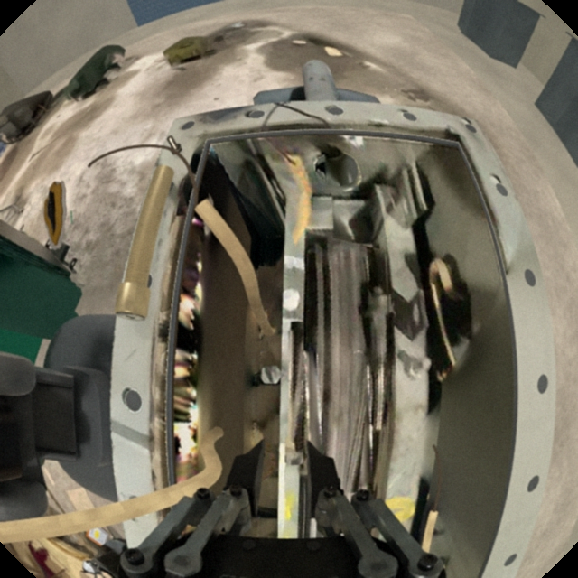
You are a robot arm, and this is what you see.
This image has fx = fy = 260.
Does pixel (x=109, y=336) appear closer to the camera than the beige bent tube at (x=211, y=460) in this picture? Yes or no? no
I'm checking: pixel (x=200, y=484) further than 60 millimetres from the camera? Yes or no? yes
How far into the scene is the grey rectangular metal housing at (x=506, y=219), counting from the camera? 160 millimetres
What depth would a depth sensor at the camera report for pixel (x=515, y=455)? 109 millimetres
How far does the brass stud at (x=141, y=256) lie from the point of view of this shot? 151 millimetres
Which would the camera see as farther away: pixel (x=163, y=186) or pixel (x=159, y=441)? pixel (x=163, y=186)
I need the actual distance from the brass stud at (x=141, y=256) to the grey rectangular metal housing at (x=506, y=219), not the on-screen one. 276 millimetres
